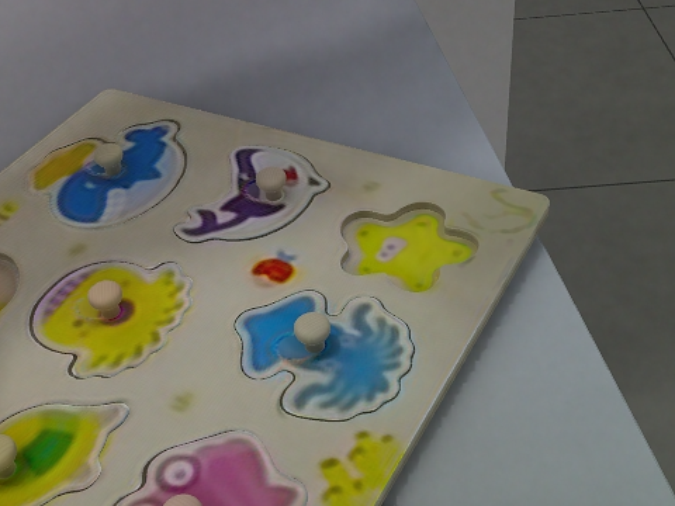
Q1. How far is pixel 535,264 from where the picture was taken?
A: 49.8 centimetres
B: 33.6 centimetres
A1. B

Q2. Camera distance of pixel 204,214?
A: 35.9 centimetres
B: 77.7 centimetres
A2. A

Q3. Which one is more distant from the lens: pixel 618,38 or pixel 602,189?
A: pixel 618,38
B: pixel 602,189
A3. A

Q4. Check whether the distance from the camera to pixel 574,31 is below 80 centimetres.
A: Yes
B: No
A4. B

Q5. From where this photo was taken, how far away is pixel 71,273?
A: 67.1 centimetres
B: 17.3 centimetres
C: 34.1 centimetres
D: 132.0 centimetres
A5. C

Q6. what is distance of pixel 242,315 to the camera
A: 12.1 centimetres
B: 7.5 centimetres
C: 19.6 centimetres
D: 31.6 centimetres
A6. D

